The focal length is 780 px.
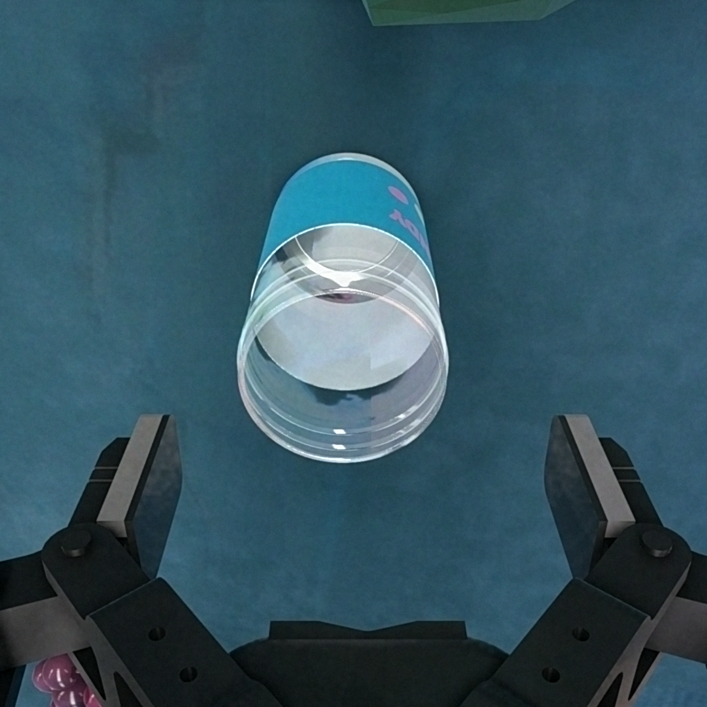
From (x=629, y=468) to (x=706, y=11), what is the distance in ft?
0.554

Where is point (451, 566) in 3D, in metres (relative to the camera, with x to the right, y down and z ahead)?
(0.048, 0.104, 0.380)

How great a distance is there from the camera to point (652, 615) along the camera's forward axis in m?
0.122

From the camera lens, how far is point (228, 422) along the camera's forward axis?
0.336 m

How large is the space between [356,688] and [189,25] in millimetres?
216

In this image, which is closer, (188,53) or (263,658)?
(263,658)

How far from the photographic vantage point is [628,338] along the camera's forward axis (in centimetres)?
31.2

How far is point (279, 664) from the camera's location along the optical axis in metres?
0.116

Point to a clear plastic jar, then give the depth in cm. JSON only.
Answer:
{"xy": [304, 337], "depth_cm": 26.0}

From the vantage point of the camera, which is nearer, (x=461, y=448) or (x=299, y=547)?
(x=461, y=448)

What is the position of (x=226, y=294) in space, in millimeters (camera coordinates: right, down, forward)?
(-49, -23, 303)

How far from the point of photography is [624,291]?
30.2cm

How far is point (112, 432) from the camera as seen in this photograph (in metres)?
0.339

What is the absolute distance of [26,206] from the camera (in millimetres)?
285

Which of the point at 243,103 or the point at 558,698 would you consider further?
the point at 243,103

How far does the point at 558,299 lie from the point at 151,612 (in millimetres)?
225

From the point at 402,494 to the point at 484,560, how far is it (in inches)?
2.31

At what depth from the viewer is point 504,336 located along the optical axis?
1.024 feet
